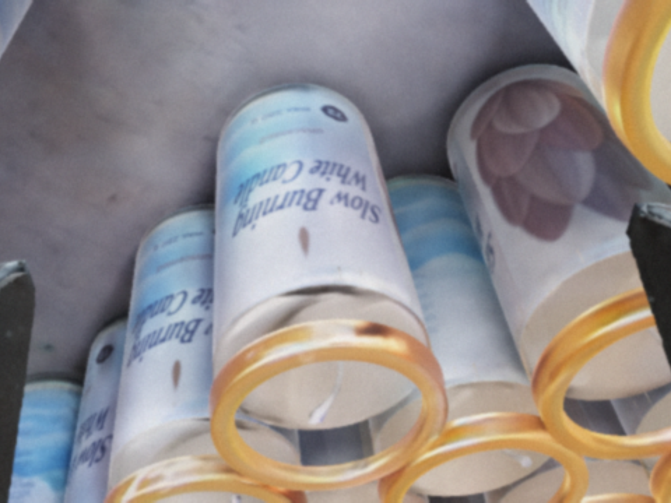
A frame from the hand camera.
What would you say the width of the candle jar located at (340, 301) is, in cm?
6.3
Tell me the distance from the viewpoint to the candle jar located at (340, 301). Measure in cm.
20.5
